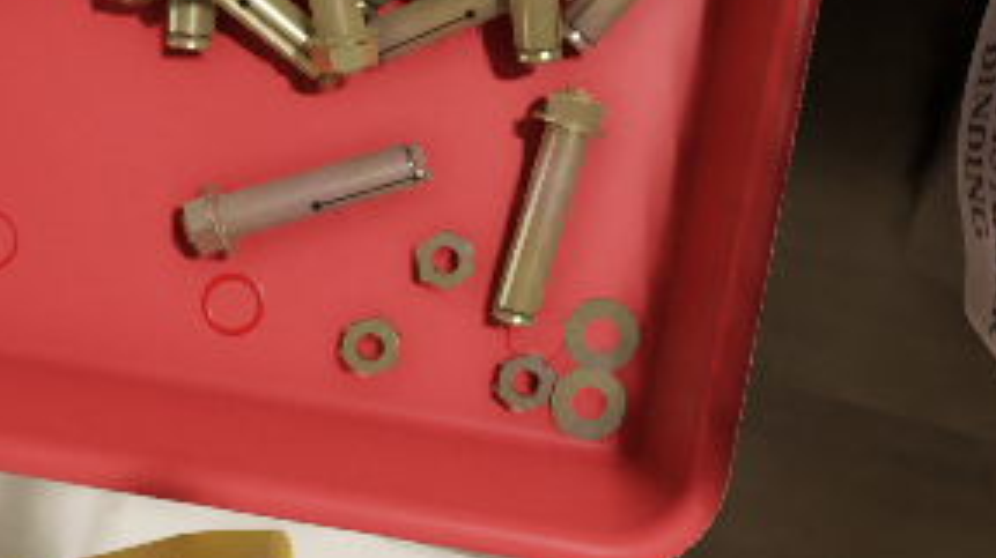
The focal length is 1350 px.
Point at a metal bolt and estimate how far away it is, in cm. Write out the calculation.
Pixel: (244, 216)
Opposite edges: (184, 225), (429, 176)
Size in pixels = √((429 − 184)² + (225 − 176)²) = 250 px
Physical size ≈ 5.9 cm
Depth = focal length × physical size ÷ size in pixels = 1350 × 5.9 ÷ 250 = 31.9 cm
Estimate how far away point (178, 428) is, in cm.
32.5
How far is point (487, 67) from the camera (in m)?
0.340
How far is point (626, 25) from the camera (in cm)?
34.0
